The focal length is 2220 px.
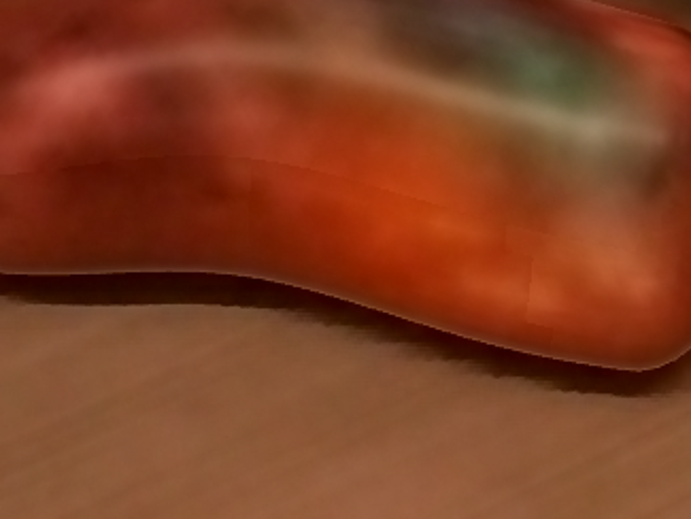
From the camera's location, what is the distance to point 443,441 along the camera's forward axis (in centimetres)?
26.1

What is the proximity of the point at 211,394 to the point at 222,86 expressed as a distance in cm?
4.0

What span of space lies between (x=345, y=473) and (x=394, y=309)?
0.021 meters

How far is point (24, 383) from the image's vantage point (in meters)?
0.267

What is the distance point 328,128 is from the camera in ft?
0.799

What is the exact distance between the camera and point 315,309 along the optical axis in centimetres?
27.1

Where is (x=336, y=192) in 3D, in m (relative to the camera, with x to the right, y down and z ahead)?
(-0.001, -0.007, 0.246)

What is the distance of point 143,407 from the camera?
0.265 meters

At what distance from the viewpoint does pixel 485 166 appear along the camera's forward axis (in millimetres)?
240

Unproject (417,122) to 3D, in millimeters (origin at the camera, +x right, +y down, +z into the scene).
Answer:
(8, -15, 241)

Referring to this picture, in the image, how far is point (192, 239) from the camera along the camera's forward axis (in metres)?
0.254

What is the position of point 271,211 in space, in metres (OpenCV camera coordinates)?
(-0.008, -0.005, 0.249)

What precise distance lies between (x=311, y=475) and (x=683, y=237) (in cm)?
5.3

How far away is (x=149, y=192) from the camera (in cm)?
25.0

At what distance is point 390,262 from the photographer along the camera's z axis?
0.248 m
